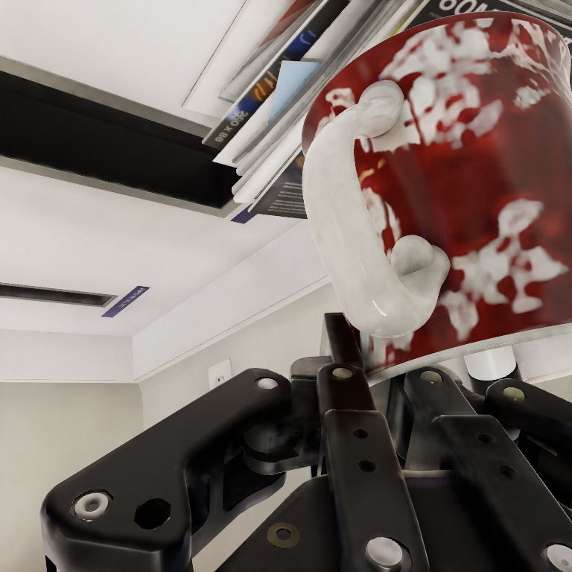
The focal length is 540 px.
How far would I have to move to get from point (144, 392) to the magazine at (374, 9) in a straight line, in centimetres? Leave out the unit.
102.5

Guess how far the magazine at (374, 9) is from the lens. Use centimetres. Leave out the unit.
37.3

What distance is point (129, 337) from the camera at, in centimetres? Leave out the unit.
123.5

